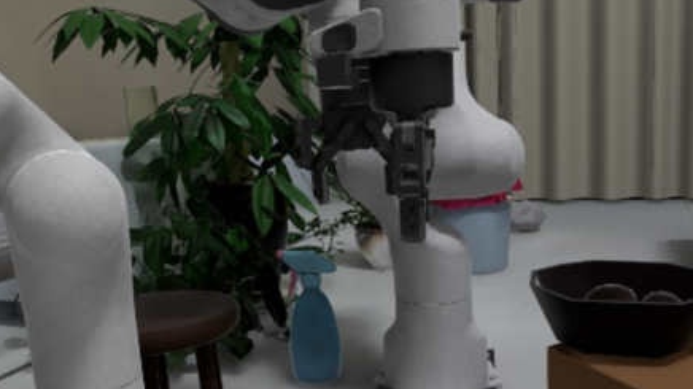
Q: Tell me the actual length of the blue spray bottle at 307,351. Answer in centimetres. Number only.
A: 15
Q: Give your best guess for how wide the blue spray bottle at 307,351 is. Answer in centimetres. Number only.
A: 8
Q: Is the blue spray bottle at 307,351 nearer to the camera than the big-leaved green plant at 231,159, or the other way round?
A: blue spray bottle
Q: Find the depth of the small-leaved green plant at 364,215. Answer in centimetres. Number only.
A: 185
